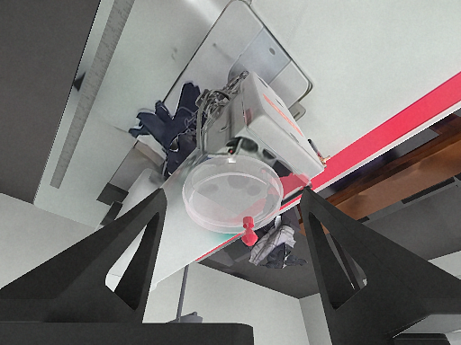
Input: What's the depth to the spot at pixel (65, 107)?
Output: 34.7 centimeters
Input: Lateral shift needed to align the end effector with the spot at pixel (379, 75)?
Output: Right 24.3 centimeters
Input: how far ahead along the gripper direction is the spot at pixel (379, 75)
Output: 25.7 centimeters
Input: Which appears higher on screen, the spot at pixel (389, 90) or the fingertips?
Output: The spot at pixel (389, 90)
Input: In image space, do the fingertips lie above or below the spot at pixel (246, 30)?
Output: Below
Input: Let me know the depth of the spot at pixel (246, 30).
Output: 27.5 centimeters
